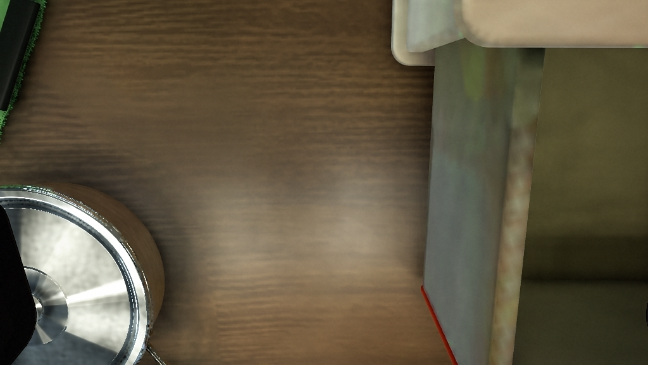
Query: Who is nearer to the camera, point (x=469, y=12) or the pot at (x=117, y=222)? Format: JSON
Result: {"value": "point (x=469, y=12)"}
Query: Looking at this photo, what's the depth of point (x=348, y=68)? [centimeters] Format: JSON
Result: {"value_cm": 19.4}
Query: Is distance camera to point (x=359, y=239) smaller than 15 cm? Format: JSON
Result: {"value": false}
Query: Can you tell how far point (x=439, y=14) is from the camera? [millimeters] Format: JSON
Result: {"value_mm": 128}
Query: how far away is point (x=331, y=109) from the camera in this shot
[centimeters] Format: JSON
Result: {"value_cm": 19.8}
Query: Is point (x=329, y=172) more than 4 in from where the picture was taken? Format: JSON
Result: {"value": true}
